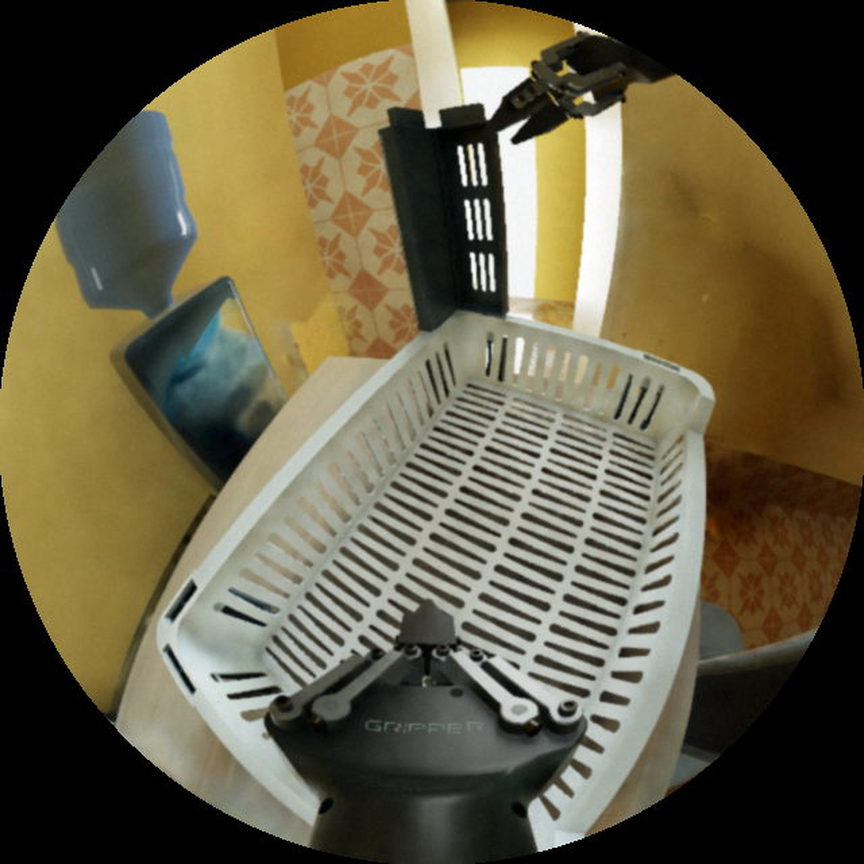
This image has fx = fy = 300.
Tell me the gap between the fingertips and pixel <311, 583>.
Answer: About 4.3 inches from pixel <311, 583>.
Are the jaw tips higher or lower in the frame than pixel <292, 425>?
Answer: The jaw tips are lower in the frame.
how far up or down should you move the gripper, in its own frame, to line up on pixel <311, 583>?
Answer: The gripper's vertical error to pixel <311, 583>, expressed in its own frame, is 0.8 inches down.
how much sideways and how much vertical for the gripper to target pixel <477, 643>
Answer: 1.3 inches right and 1.8 inches down to line up with pixel <477, 643>.
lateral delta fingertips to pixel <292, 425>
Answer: Probably 6.9 inches left.
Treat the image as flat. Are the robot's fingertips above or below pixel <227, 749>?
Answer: In the image, the robot's fingertips are above pixel <227, 749>.
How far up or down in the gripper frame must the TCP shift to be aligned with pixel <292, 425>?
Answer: Nudge it 4.8 inches up.
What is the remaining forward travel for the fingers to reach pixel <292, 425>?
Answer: Roughly 7.1 inches ahead of the tips.
